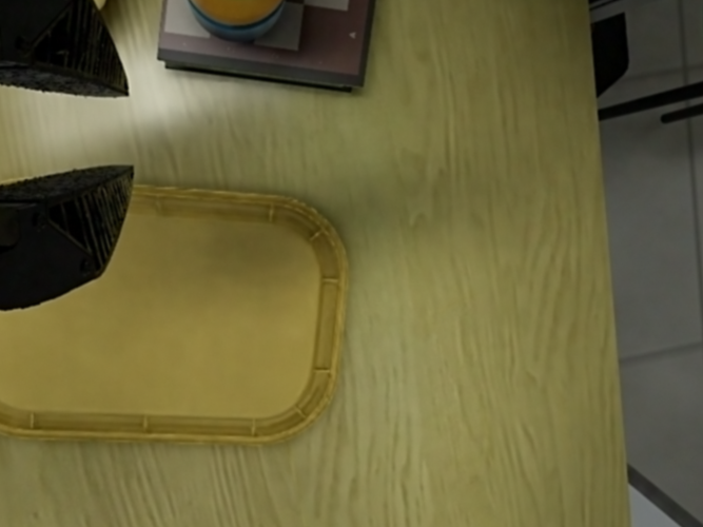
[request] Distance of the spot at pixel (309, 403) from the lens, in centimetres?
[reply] 40.0 centimetres
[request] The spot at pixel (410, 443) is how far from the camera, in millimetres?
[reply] 423 millimetres
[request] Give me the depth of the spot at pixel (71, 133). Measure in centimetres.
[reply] 33.0 centimetres
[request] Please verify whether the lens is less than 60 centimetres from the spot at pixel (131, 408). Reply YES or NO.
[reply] YES
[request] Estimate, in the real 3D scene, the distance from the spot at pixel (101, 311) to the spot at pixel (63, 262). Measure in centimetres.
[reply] 23.6 centimetres
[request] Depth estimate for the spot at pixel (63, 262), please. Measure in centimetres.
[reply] 13.5 centimetres
